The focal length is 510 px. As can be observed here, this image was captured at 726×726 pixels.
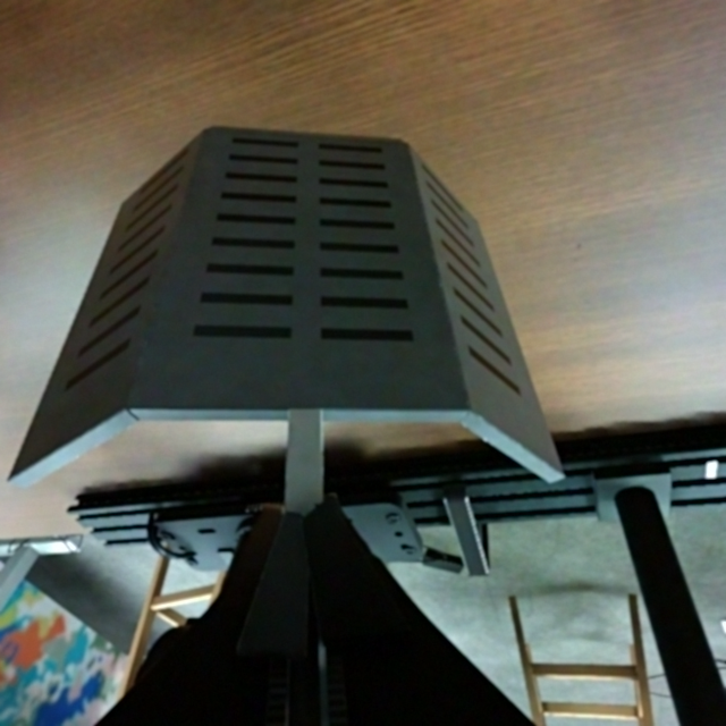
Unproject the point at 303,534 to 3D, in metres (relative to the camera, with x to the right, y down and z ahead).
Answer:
(-0.008, 0.023, 0.068)

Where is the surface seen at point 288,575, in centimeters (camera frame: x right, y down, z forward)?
(-0.8, 2.4, 5.7)

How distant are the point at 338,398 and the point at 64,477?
446mm

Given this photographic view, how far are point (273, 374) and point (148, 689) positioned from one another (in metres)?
0.060

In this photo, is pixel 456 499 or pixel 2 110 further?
pixel 456 499

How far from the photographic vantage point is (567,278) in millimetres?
260

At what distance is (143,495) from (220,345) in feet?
1.281

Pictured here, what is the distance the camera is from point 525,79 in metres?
0.207

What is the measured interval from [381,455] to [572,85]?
0.251 meters

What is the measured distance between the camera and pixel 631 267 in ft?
0.824

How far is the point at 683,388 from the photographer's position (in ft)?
0.962

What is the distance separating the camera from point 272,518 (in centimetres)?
7.9

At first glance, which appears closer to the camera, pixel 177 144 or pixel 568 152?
pixel 568 152

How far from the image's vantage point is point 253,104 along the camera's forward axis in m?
0.228

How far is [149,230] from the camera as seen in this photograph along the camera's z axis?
13.3 centimetres

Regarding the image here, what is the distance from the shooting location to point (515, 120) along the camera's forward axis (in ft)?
0.712

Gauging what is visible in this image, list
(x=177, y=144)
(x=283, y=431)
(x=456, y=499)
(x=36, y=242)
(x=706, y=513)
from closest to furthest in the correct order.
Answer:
1. (x=177, y=144)
2. (x=36, y=242)
3. (x=456, y=499)
4. (x=283, y=431)
5. (x=706, y=513)
